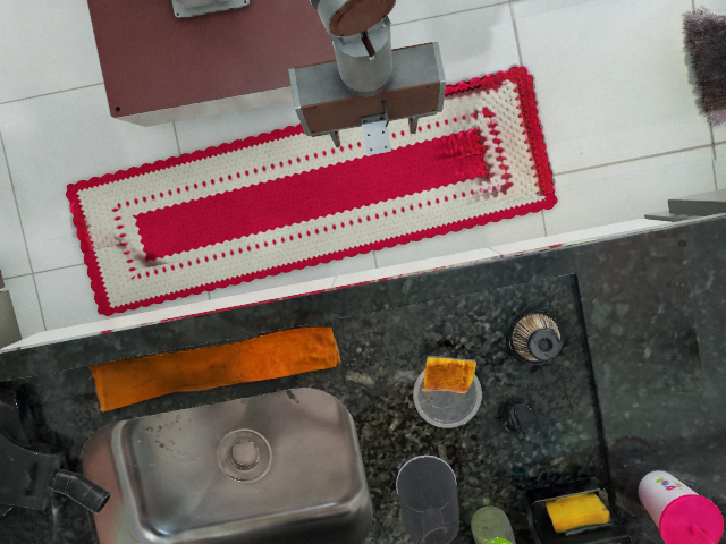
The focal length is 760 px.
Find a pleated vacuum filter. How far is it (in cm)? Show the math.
Pixel: (541, 342)
Edge pixels: (505, 336), (564, 336)
Span in the image = 564 - 505 = 59 px
Physical span ≈ 9.4 cm
Distance = focal length · physical span / span in the image = 760 · 9.4 / 59 = 121.1 cm
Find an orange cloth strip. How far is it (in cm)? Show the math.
Pixel: (292, 357)
Edge pixels: (96, 388), (335, 342)
Span in the image = √((335 - 96)² + (388 - 342)²) = 243 px
Physical span ≈ 40.4 cm
Distance = focal length · physical span / span in the image = 760 · 40.4 / 243 = 126.4 cm
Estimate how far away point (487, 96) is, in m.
2.11
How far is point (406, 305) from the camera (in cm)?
122.6
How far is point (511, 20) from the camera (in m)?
2.09
